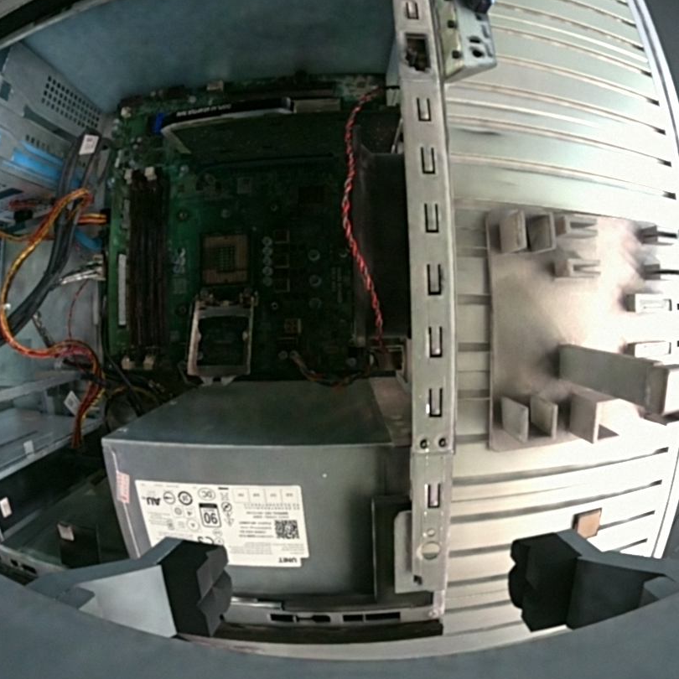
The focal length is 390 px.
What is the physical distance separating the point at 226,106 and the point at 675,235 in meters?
0.401

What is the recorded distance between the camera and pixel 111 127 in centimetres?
29.1

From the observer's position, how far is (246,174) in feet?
0.931

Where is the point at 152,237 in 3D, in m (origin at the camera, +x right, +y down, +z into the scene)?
(-0.149, -0.079, 0.282)

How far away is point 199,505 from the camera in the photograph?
0.516 ft

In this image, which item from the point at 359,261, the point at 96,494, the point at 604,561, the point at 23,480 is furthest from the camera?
the point at 96,494

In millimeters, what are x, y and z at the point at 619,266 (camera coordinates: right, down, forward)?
(260, -67, 297)

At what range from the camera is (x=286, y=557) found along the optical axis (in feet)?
0.521

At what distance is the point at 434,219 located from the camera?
0.430 ft

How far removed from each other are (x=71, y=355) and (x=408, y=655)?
17.95 inches

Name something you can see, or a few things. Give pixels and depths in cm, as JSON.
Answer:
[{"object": "graphics card", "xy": [201, 125], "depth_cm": 21.0}, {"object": "parts holder tray", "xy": [549, 378], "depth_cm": 30.6}]

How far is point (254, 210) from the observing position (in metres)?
0.286

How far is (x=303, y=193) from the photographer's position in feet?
0.922

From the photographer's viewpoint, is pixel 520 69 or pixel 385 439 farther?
pixel 520 69

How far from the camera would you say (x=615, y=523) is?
13.19 inches

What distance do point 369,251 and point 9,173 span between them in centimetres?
26.7

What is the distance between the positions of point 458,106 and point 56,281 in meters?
0.360

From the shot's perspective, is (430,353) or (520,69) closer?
(430,353)
